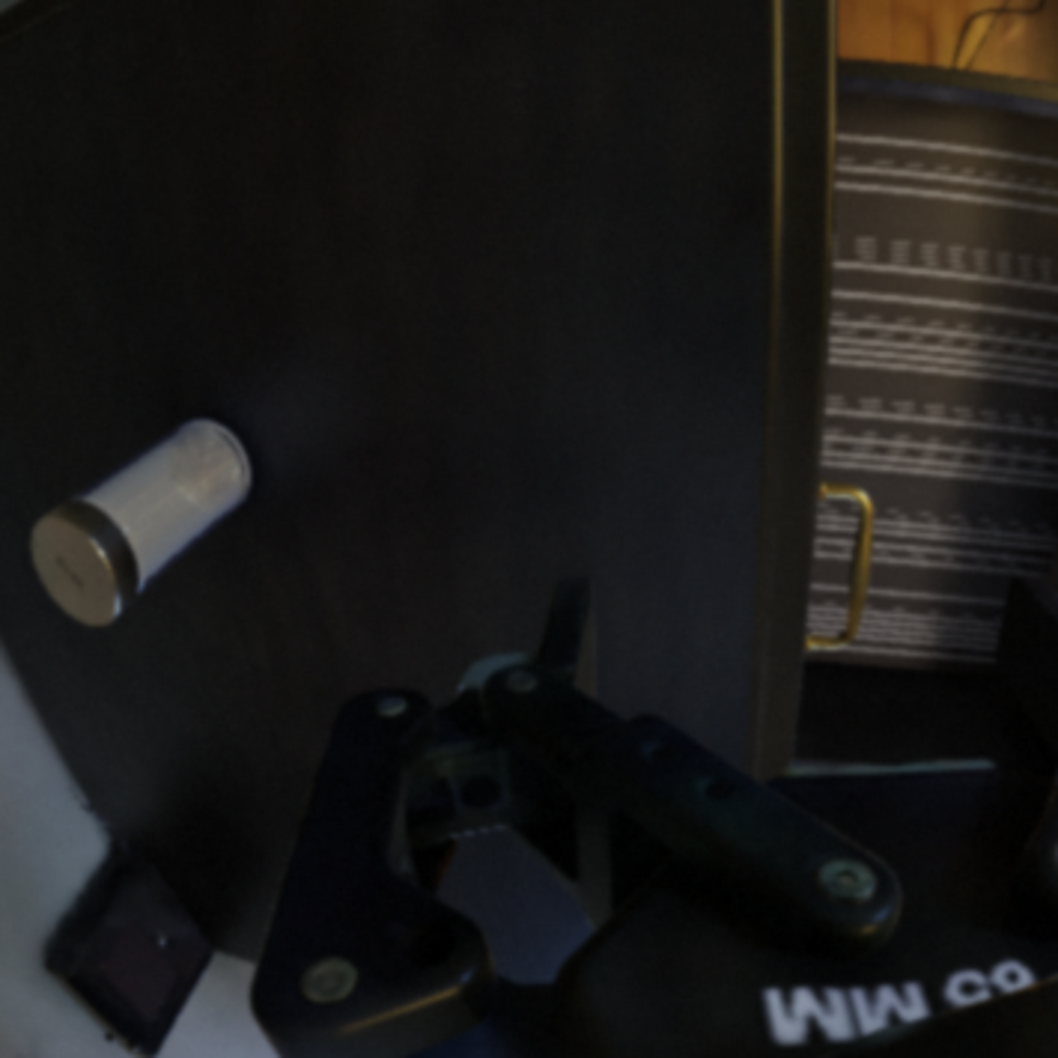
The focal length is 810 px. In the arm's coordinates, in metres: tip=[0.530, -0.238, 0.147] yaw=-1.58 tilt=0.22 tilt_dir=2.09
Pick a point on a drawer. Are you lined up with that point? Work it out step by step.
Drawer: at (847, 636)
Where the gripper would land: (804, 416)
Offset right in the image ≈ 0.039 m
Offset up in the image ≈ -0.171 m
Image right, in the arm's axes = (cos(yaw), sin(yaw)) = (cos(-1.58), sin(-1.58)) = (-0.009, -1.000)
Image up, in the arm's axes = (-sin(yaw), cos(yaw)) = (1.000, -0.009)
Move = offset right * image right + offset up * image up = 0.039 * (-0.009, -1.000) + (-0.171) * (1.000, -0.009) = (-0.171, -0.037) m
Target = tip + move = (0.530, -0.238) + (-0.171, -0.037) = (0.359, -0.275) m
Distance to move = sqrt((-0.171)^2 + (-0.037)^2) = 0.175 m
Lined up (within 0.02 m)? 0.175 >= 0.02, so no
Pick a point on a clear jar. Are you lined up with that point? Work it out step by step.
Clear jar: at (168, 502)
Where the gripper would land: (804, 416)
Offset right in the image ≈ -0.217 m
Offset up in the image ≈ -0.017 m
Image right, in the arm's axes = (cos(yaw), sin(yaw)) = (cos(-1.58), sin(-1.58)) = (-0.009, -1.000)
Image up, in the arm's axes = (-sin(yaw), cos(yaw)) = (1.000, -0.009)
Move = offset right * image right + offset up * image up = -0.217 * (-0.009, -1.000) + (-0.017) * (1.000, -0.009) = (-0.015, 0.217) m
Target = tip + move = (0.530, -0.238) + (-0.015, 0.217) = (0.515, -0.021) m
Distance to move = sqrt((-0.015)^2 + 0.217^2) = 0.218 m
Lined up (within 0.02 m)? 0.218 >= 0.02, so no
